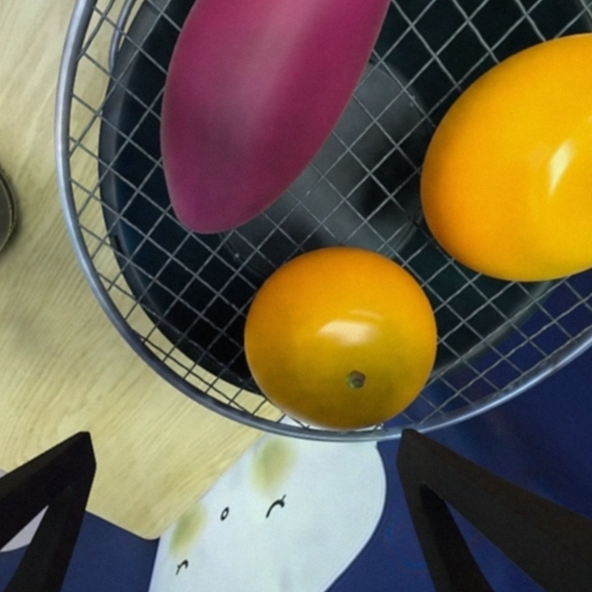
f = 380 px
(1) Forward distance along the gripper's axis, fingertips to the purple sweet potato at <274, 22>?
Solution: Something like 3 centimeters.
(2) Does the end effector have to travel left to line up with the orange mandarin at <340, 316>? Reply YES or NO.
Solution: NO
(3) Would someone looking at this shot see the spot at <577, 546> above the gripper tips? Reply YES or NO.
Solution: NO.
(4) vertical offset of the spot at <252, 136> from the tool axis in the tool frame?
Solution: The up/down offset of the spot at <252, 136> from the tool axis, in the gripper's own frame, is 8 centimeters up.
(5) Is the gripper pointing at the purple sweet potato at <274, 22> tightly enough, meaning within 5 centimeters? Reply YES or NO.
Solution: NO
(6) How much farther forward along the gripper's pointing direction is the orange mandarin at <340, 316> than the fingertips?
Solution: Roughly 3 centimeters.
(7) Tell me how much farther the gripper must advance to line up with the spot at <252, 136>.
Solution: 3 centimeters or so.
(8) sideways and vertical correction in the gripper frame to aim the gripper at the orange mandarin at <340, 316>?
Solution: The gripper should go 3 centimeters right and 3 centimeters up.
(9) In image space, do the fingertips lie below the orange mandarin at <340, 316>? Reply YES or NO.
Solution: YES.
